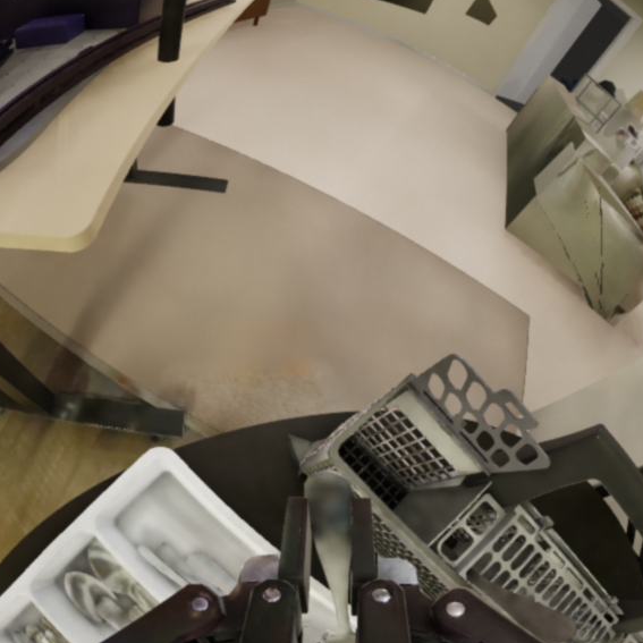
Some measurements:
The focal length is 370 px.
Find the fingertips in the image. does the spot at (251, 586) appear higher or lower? Lower
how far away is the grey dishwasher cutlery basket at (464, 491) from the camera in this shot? 252 mm
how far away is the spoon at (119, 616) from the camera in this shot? 208 mm
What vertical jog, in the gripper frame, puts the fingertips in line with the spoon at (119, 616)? Down by 190 mm
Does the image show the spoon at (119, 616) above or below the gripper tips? Below
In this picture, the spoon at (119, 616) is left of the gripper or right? Left
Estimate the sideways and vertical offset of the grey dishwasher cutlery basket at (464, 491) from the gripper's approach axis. Right by 95 mm, down by 86 mm
